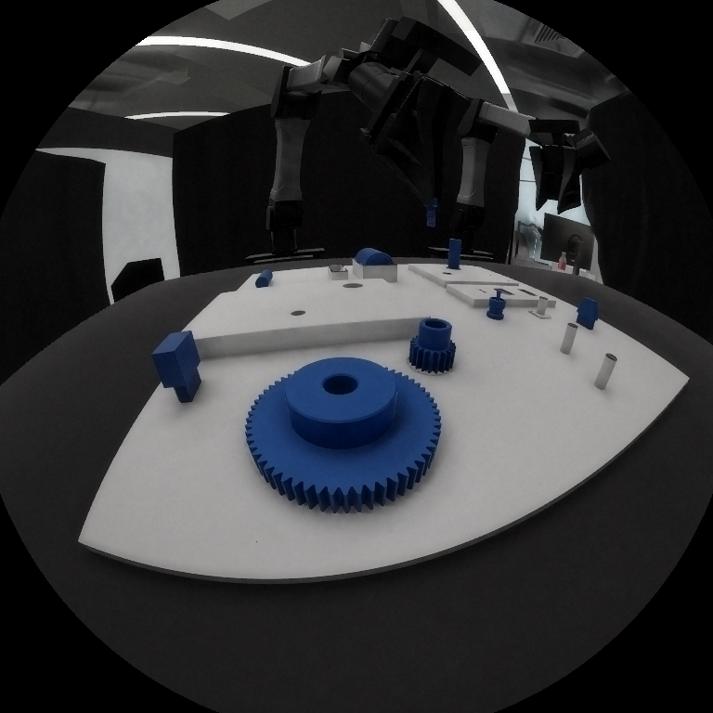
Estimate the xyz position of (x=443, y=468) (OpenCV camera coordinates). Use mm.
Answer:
(26, 34, 72)

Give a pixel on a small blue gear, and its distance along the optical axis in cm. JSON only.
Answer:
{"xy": [431, 341], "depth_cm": 11.5}

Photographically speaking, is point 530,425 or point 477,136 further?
point 477,136

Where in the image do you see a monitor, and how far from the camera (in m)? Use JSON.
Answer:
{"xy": [554, 234], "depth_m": 1.370}

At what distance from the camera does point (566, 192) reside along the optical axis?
10.26 inches

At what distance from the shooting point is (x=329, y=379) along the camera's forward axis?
0.081 meters

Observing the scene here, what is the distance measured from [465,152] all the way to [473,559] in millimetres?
801

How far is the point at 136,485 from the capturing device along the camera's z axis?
58 mm

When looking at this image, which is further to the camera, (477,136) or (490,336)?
(477,136)

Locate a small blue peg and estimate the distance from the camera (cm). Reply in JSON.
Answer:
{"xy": [590, 309], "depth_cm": 16.5}

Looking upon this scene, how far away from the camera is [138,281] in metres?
1.126

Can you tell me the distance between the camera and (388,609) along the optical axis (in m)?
0.040

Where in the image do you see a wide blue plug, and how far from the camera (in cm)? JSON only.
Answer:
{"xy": [183, 352], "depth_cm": 9.3}

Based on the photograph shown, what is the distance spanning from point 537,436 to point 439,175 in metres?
0.230

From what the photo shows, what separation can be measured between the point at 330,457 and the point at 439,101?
0.954 feet

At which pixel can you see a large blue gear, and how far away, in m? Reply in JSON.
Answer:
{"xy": [329, 436], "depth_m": 0.066}

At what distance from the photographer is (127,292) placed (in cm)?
107.8

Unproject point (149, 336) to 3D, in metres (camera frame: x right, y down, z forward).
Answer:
(-0.186, -0.018, 0.184)

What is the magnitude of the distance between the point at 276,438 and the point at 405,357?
0.081m

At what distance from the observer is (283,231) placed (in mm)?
566

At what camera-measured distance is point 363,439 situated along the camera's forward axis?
0.068 meters

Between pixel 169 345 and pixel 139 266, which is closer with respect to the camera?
pixel 169 345
